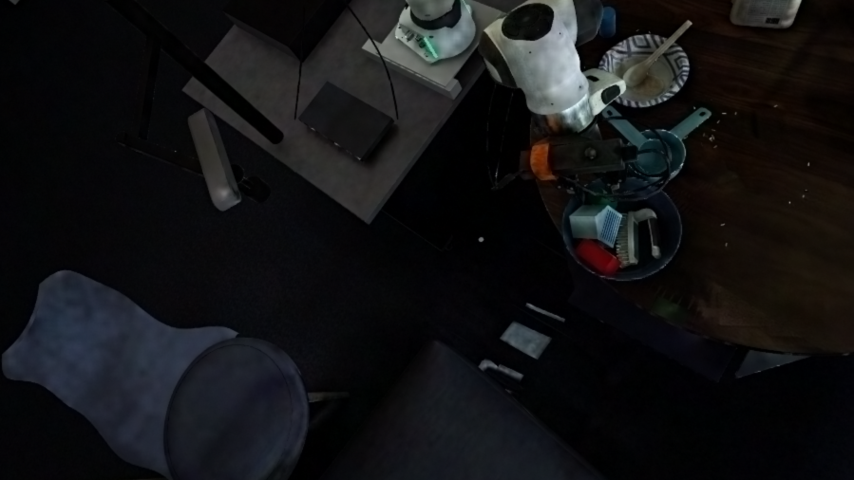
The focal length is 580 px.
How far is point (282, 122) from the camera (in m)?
1.71
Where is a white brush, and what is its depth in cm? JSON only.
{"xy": [627, 229], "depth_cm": 96.3}
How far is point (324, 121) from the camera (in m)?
1.59
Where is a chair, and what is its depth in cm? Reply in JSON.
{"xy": [206, 417], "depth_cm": 184.9}
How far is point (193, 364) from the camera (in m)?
1.95
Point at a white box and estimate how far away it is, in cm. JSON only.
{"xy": [603, 220], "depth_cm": 93.9}
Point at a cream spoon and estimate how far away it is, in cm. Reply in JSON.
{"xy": [629, 76], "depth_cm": 108.0}
